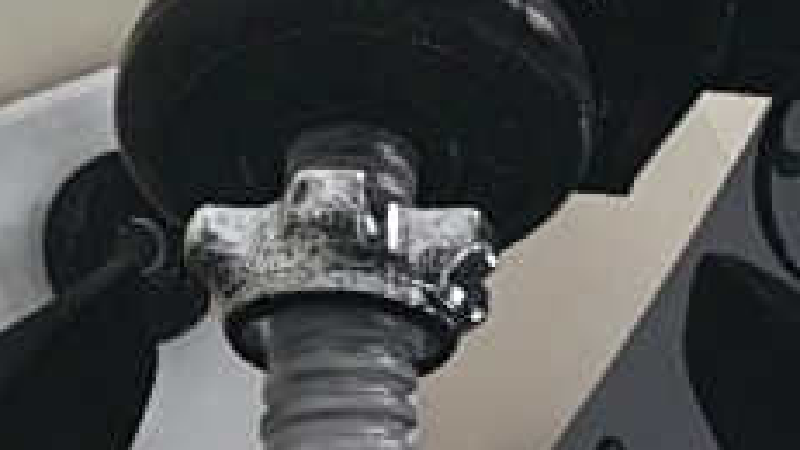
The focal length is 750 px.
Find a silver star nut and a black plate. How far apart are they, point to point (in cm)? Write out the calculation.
Silver star nut: at (306, 233), depth ~ 10.5 cm
Black plate: at (493, 36), depth ~ 11.4 cm
Gap across the image ~ 4.0 cm
Depth gap = 11.4 - 10.5 = 0.9 cm
Distance = sqrt(gap across the image**2 + depth gap**2) = sqrt(4.0**2 + 0.9**2) = 4.1 cm
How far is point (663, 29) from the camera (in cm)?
17.8
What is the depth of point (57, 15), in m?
0.35
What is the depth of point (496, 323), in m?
0.49
